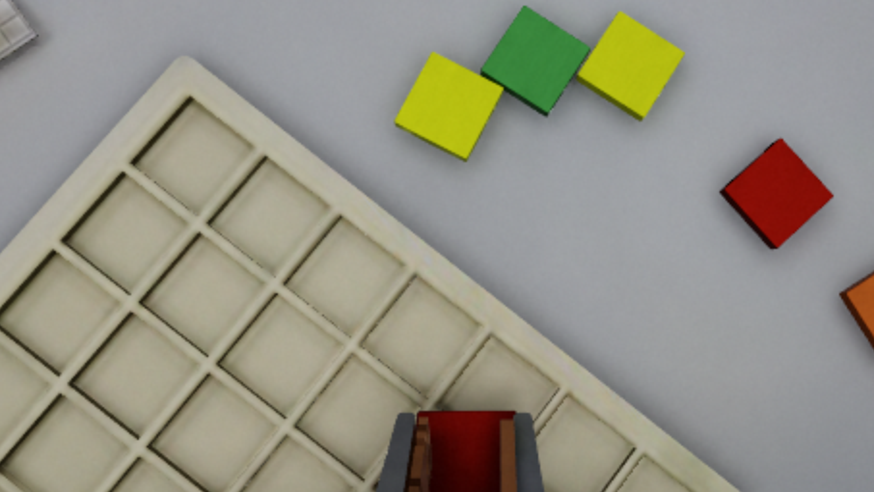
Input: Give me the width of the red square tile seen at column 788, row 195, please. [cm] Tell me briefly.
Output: Somewhere near 2.6 centimeters.
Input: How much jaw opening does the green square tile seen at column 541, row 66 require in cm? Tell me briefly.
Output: I'd put it at 2.5 centimeters.
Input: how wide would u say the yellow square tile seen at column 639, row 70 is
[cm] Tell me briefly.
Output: 2.5 centimeters
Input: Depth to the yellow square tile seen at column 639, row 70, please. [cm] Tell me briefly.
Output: Somewhere near 17.4 centimeters.
